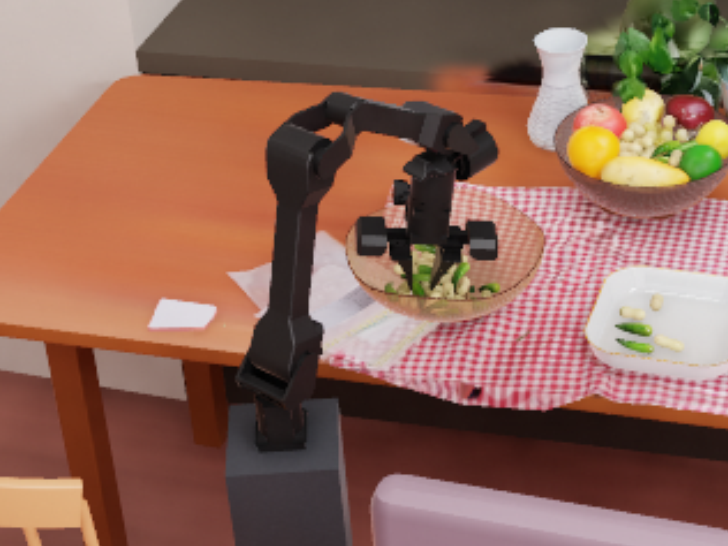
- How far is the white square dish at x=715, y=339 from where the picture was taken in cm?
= 253
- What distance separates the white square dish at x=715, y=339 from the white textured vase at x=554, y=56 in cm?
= 57
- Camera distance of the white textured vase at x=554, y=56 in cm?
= 289
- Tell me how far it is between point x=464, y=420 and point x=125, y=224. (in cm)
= 96
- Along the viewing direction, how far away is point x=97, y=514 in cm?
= 316
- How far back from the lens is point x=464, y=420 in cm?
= 359
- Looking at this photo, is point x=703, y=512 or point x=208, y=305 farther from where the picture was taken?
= point x=703, y=512
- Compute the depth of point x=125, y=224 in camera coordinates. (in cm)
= 288
